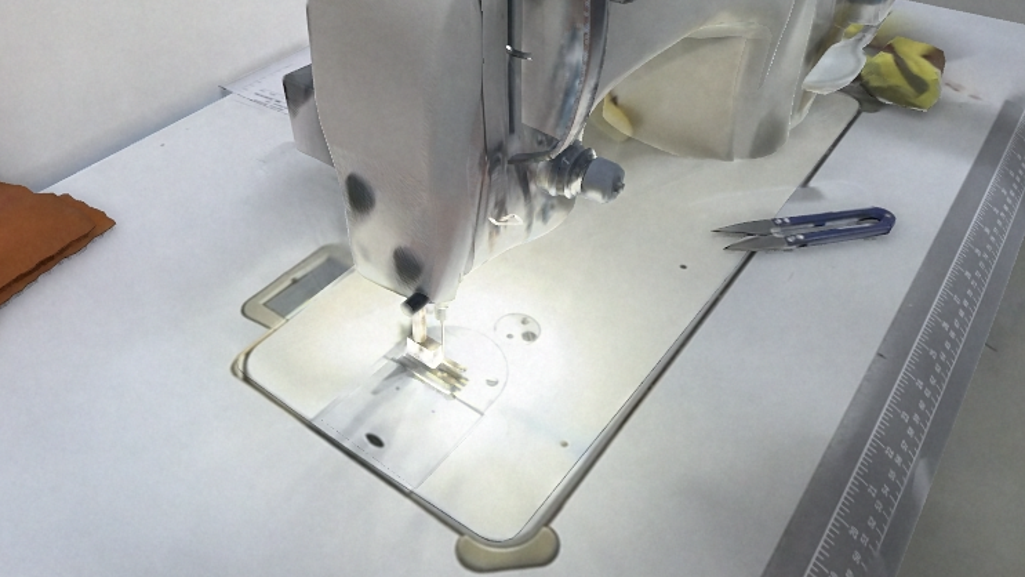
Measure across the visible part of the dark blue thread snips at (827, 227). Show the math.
Real span: about 9.3 cm
Opposite edges: (740, 238), (896, 219)
Apparent span = sqrt((896 - 740)^2 + (238 - 219)^2) = 157 px
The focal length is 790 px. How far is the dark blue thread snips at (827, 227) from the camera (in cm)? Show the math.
Depth = focal length * real span / apparent span = 790 * 9.3 / 157 = 46.8 cm
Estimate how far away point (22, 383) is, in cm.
40.6
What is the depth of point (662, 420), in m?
0.370
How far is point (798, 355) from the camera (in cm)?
39.7
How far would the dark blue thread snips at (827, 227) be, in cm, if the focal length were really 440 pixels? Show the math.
Depth = focal length * real span / apparent span = 440 * 9.3 / 157 = 26.1 cm
